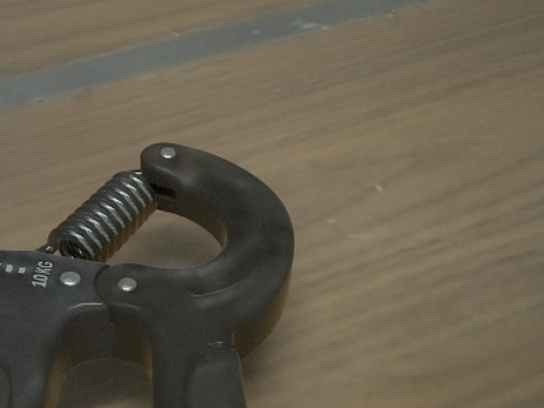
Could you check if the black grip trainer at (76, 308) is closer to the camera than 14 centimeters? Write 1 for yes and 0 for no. 0
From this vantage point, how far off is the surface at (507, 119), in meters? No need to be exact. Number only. 0.31
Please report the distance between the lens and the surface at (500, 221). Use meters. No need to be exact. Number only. 0.28
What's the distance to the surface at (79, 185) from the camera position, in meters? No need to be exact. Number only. 0.28
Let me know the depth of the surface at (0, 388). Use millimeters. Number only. 166
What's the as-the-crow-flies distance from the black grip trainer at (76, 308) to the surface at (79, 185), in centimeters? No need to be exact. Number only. 10
